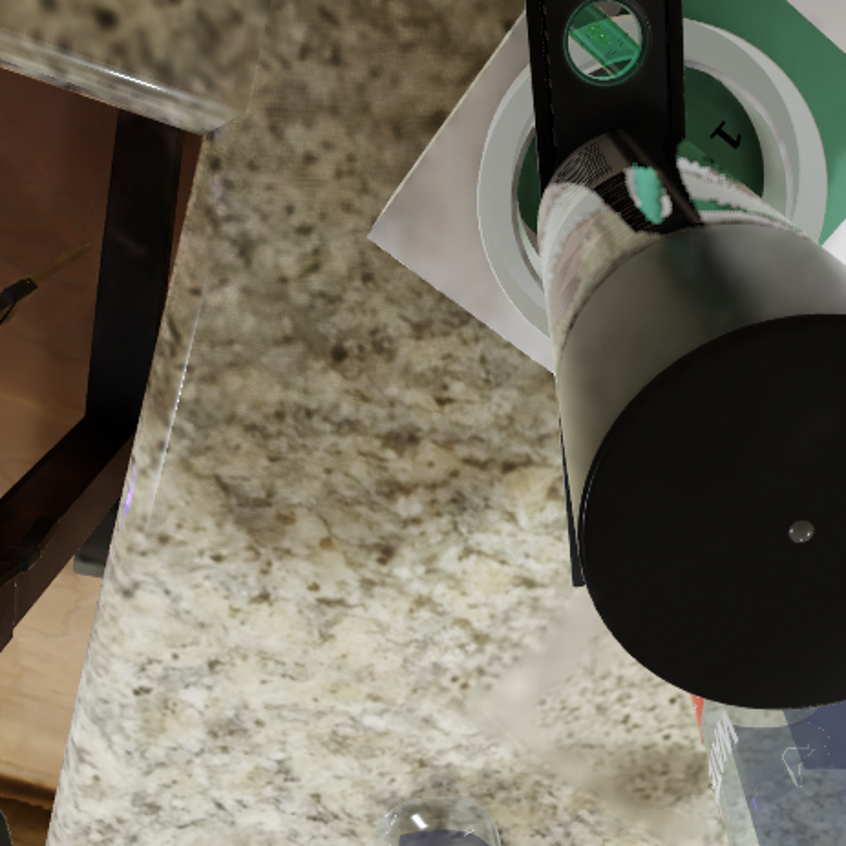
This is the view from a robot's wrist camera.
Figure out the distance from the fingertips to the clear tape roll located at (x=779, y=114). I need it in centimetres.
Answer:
23.5 cm
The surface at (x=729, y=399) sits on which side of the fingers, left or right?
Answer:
Right
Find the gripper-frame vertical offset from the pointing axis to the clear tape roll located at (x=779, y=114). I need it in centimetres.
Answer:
Up 3.6 cm
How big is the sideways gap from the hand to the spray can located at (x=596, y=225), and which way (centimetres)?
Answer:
Right 0.9 cm
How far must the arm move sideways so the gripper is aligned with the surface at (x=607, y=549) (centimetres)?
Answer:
Right 0.5 cm
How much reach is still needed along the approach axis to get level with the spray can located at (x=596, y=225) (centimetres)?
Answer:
11.4 cm
